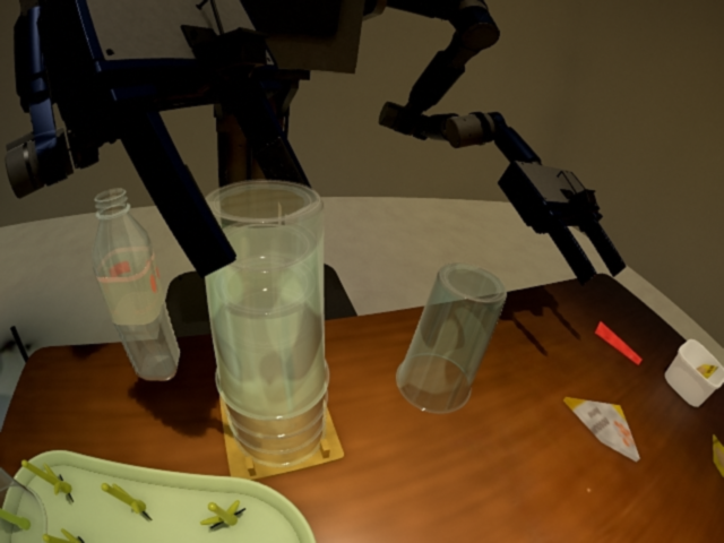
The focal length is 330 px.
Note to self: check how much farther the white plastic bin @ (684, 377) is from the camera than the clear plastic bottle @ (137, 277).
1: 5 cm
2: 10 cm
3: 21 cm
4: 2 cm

2

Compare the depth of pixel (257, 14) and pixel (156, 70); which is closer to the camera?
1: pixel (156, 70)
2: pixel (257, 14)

1

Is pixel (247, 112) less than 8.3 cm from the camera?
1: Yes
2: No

2

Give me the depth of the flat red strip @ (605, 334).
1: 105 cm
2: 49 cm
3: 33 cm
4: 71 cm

2

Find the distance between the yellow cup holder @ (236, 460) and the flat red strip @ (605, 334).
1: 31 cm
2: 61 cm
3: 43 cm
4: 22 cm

2

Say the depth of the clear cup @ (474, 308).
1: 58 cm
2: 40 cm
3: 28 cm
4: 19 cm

3

